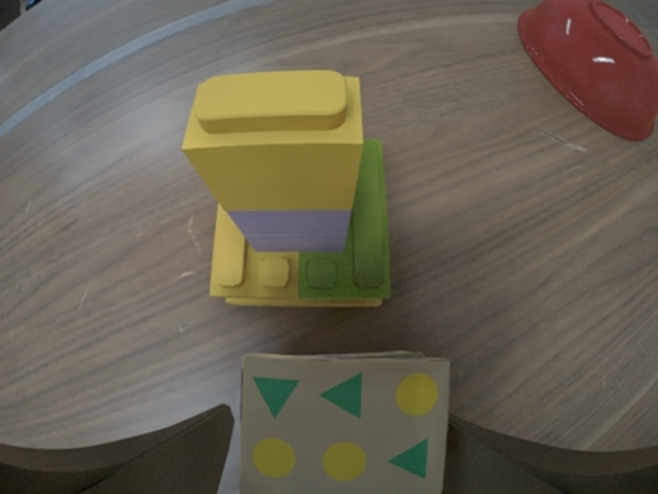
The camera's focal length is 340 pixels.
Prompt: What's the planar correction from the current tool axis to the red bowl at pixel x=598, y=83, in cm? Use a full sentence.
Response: The planar move that aligns the end effector with the red bowl at pixel x=598, y=83 is 18.7 cm right and 12.8 cm up.

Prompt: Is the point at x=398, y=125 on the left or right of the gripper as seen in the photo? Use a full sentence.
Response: Relative to the end effector, the point at x=398, y=125 falls on the right.

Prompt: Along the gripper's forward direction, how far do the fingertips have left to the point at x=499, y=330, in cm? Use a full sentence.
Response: The gripper's remaining advance to be level with the point at x=499, y=330 is 3.6 cm.

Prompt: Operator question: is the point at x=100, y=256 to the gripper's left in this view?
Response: yes

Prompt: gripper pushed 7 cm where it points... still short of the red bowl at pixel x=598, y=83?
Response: yes

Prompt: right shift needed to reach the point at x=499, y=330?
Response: yes

